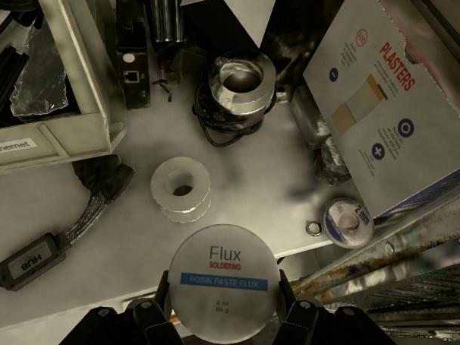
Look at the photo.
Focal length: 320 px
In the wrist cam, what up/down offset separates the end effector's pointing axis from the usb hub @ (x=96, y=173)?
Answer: 0.051m up.
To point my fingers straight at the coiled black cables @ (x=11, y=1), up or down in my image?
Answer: It has to go up to point at the coiled black cables @ (x=11, y=1).
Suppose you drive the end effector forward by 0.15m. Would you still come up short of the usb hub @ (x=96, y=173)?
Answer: Nope
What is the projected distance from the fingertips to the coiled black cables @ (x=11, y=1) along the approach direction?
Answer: About 0.082m.
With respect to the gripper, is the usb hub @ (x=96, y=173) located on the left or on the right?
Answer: Left.
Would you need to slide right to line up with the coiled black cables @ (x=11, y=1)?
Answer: Nope
